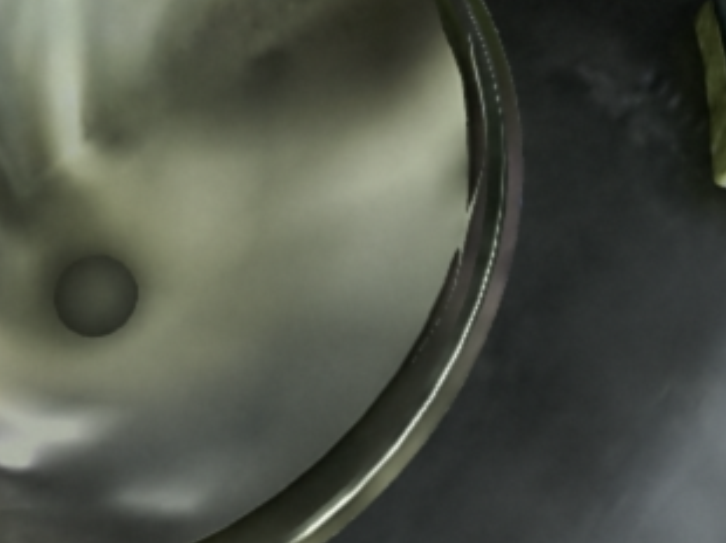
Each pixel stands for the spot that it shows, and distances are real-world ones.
Going straight from the point at <427, 525> to the point at <225, 33> covers 10.0 cm.
In the real scene, the point at <169, 373> and the point at <296, 335> are separated by 2.5 cm, point to point.
Between the point at <645, 504> and the point at <699, 136>, the distance is 11.0 cm.
The point at <645, 504> appears at a camera distance of 14.3 cm.
The distance between the lens and the point at <225, 33> is 9.4 cm.
The range from the camera to the point at <427, 525> is 13.2 cm.
Relative to the camera, the point at <169, 373> sits at a depth of 8.9 cm.
